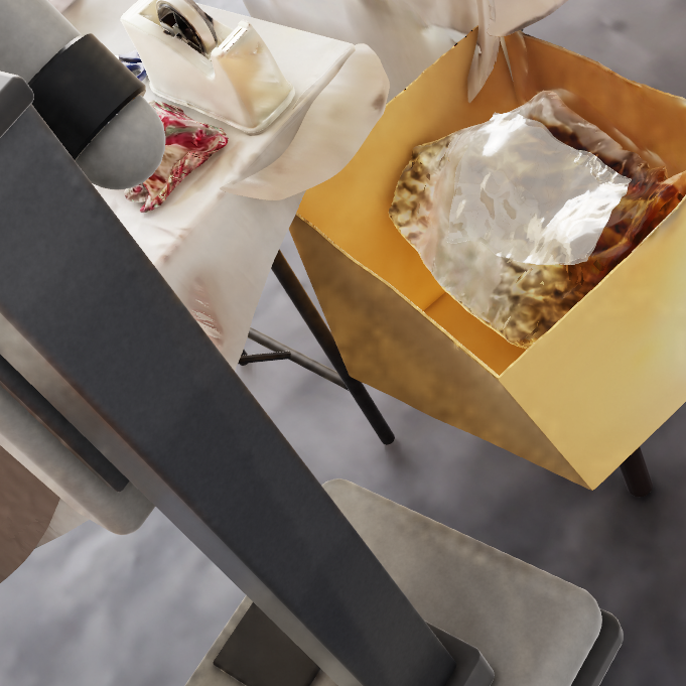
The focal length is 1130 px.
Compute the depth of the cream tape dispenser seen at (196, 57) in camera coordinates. About 4.2 feet.
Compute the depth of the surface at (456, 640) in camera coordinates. About 4.5 feet.
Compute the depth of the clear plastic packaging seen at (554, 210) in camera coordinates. About 4.5 feet.
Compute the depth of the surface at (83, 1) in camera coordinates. About 5.2 feet.
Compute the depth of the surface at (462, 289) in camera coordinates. About 4.8 feet.
